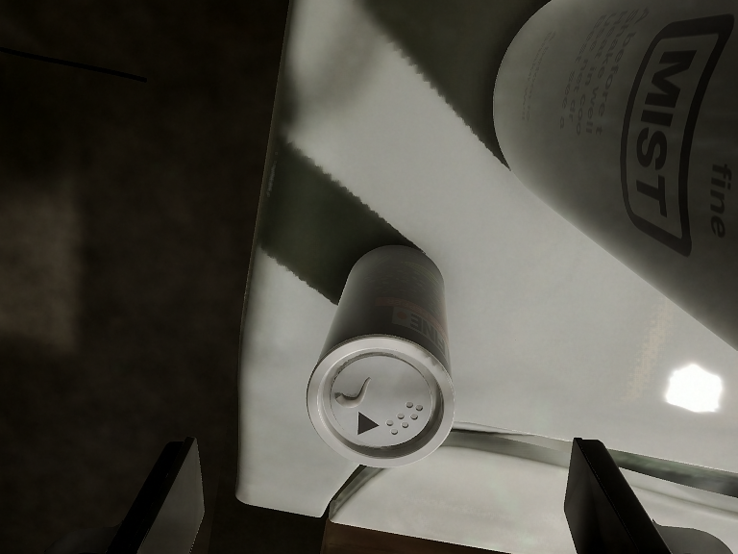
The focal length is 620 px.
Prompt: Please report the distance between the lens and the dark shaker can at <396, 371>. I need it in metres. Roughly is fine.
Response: The camera is separated from the dark shaker can at <396, 371> by 0.17 metres.

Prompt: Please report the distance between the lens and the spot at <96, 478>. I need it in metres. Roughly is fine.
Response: The camera is separated from the spot at <96, 478> by 1.37 metres.

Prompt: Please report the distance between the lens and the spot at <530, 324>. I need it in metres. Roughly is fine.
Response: The camera is separated from the spot at <530, 324> by 0.26 metres.

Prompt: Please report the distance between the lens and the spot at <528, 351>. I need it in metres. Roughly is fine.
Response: The camera is separated from the spot at <528, 351> by 0.26 metres.

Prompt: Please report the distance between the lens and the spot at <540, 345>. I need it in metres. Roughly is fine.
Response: The camera is separated from the spot at <540, 345> by 0.26 metres.

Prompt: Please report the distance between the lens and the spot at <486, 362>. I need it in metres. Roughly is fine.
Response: The camera is separated from the spot at <486, 362> by 0.27 metres.

